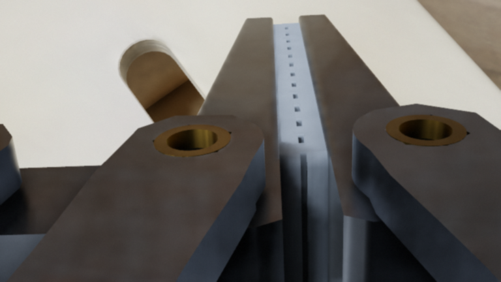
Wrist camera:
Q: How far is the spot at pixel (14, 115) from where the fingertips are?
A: My estimate: 9.7 cm.
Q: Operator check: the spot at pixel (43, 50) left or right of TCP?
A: left
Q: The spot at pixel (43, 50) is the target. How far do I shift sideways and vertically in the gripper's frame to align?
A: The alignment correction needed for the spot at pixel (43, 50) in the gripper's frame is 6.9 cm to the left and 1.3 cm down.
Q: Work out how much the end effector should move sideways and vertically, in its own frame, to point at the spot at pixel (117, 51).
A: You'd move 4.7 cm to the left and 1.3 cm down.
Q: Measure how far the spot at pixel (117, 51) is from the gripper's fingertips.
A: Approximately 8.2 cm.
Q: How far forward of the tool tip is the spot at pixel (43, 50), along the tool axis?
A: About 6.7 cm.
